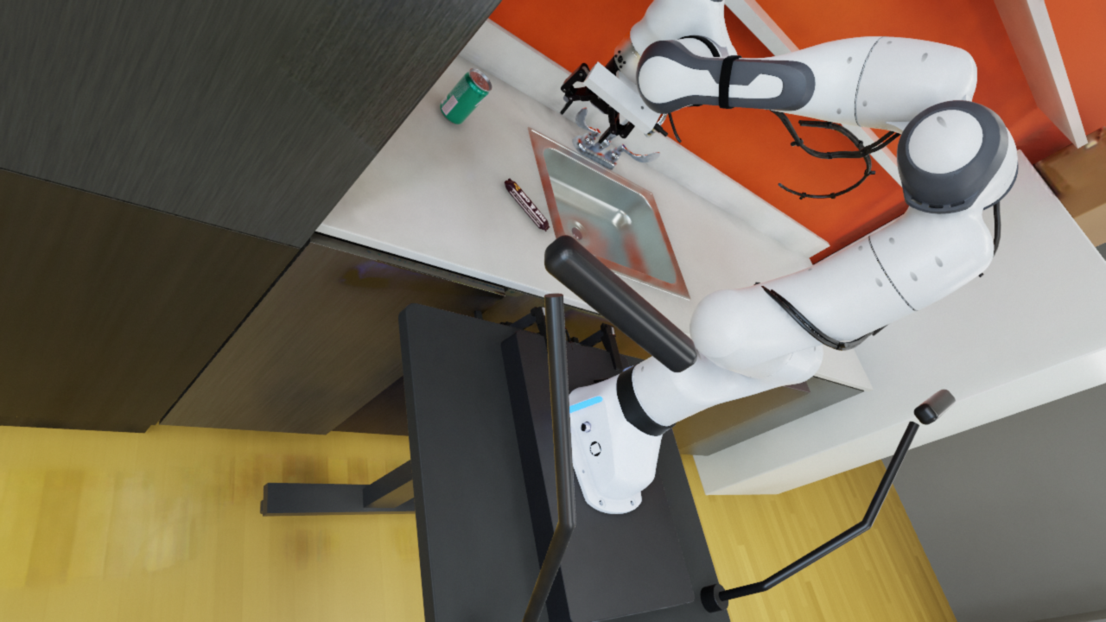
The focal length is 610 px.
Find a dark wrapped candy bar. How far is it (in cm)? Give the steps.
Location: (530, 208)
Endpoints: (506, 180), (547, 229)
Apparent size = sqrt((547 - 506)^2 + (229 - 180)^2) = 64 px
Actual size: about 12.9 cm
Distance from the camera = focal length * actual size / apparent size = 610 * 12.9 / 64 = 123.0 cm
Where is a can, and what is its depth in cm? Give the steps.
Location: (464, 103)
Endpoints: (445, 118), (484, 75)
Apparent size = sqrt((484 - 445)^2 + (118 - 75)^2) = 58 px
Actual size: about 11.3 cm
Distance from the camera = focal length * actual size / apparent size = 610 * 11.3 / 58 = 118.8 cm
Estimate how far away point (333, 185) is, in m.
0.79
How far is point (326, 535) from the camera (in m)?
1.53
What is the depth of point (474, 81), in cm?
116.6
